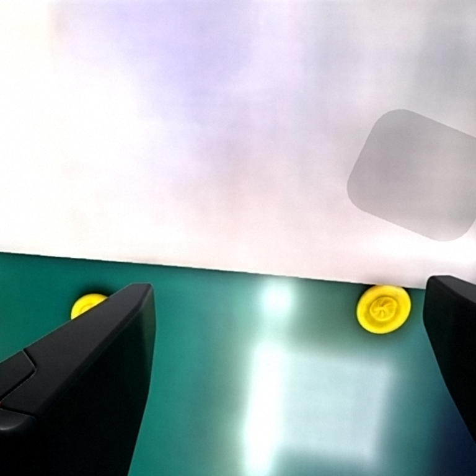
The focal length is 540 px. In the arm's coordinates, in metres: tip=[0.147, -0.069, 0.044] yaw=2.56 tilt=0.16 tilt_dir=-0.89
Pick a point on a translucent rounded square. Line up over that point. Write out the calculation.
Translucent rounded square: at (403, 165)
Going straight down, the gripper lands at: (300, 197)
Error right in the image ≈ 0.033 m
Error up in the image ≈ 0.012 m
Image right, in the arm's axes = (cos(yaw), sin(yaw)) = (cos(2.56), sin(2.56)) = (-0.836, 0.549)
Image up, in the arm's axes = (-sin(yaw), cos(yaw)) = (-0.549, -0.836)
Move = error right * image right + error up * image up = 0.033 * (-0.836, 0.549) + 0.012 * (-0.549, -0.836) = (-0.034, 0.008) m
Goal = tip + move = (0.147, -0.069) + (-0.034, 0.008) = (0.113, -0.061) m
Length of the move = sqrt((-0.034)^2 + 0.008^2) = 0.035 m
Lined up already (within 0.02 m)? 0.035 >= 0.02, so no
